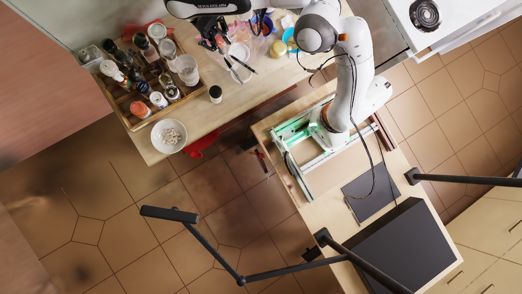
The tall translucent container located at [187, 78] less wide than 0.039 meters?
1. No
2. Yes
1
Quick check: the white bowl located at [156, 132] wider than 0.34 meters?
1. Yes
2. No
2
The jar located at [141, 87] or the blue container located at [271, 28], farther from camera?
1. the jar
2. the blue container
2
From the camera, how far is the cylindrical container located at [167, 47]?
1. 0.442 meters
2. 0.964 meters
2
